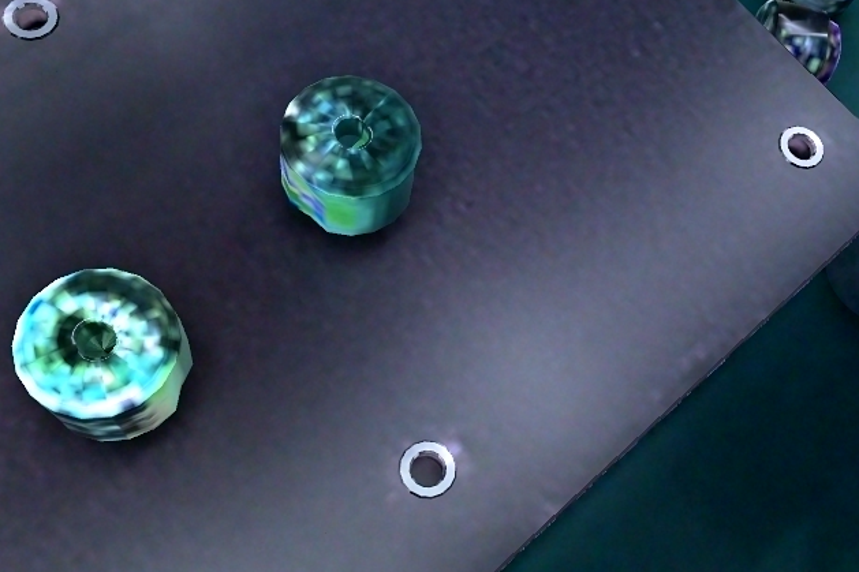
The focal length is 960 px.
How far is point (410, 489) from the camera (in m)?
0.13
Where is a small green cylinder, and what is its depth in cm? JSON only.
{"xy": [342, 165], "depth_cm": 12.5}
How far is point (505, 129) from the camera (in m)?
0.15
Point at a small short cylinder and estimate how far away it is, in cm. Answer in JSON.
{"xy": [68, 361], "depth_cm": 11.1}
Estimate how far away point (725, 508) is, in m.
0.18
